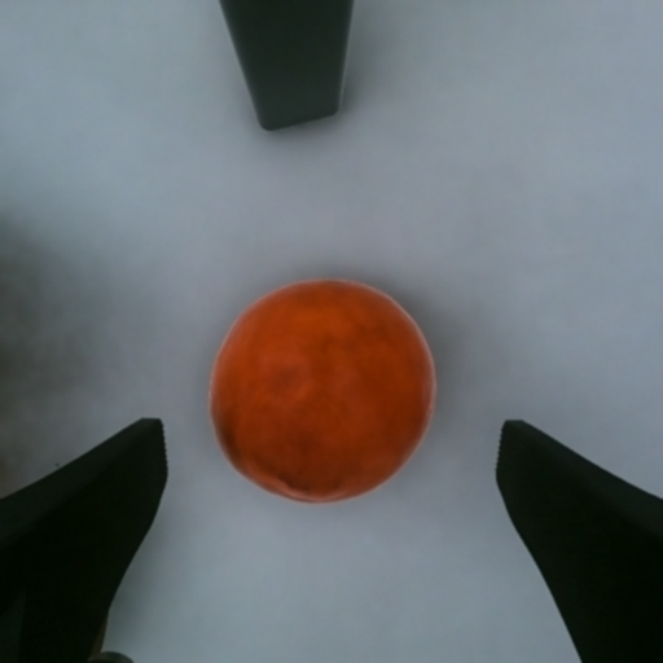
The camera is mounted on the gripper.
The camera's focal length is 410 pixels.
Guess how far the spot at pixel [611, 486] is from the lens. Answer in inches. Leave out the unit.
3.3
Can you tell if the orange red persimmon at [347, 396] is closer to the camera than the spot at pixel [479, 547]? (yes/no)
yes
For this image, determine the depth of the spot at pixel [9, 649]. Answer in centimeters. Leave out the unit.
6.3
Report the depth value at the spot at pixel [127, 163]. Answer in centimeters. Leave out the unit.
16.2
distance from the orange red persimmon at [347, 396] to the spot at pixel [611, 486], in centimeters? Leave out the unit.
6.1
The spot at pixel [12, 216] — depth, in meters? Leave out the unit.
0.161
